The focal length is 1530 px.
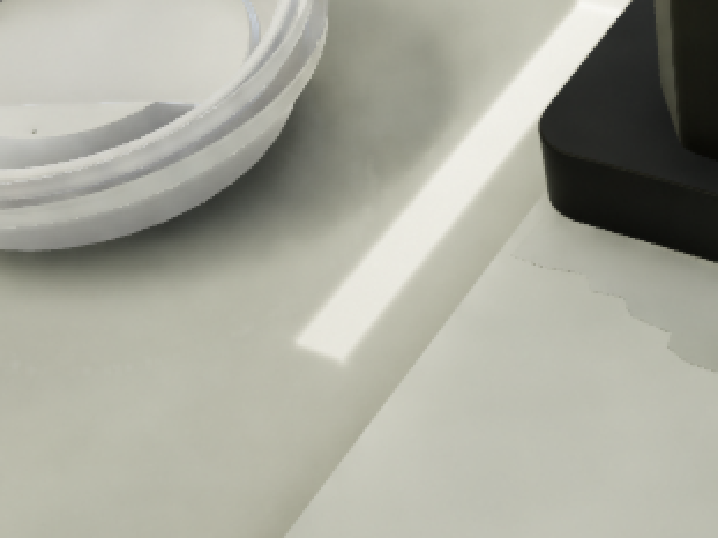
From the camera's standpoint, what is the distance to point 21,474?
235 millimetres

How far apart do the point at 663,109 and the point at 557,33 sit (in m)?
0.059

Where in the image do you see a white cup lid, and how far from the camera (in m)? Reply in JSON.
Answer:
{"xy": [1, 88], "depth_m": 0.290}

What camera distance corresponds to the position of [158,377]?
0.244 m

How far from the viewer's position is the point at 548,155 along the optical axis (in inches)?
9.26

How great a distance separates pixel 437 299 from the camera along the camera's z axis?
0.244 meters

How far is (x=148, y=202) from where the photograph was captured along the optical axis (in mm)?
264

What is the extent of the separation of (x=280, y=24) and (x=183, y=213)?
3.7 centimetres

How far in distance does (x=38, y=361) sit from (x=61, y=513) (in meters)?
0.032

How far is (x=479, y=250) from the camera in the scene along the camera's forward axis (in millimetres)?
250

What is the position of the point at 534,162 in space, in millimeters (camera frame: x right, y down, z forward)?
(30, -18, 262)

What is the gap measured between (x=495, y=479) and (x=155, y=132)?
0.087 meters

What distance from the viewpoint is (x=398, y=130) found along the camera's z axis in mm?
276

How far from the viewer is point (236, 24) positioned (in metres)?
0.289

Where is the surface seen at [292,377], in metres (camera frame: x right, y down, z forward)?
(-0.010, 0.016, 0.238)
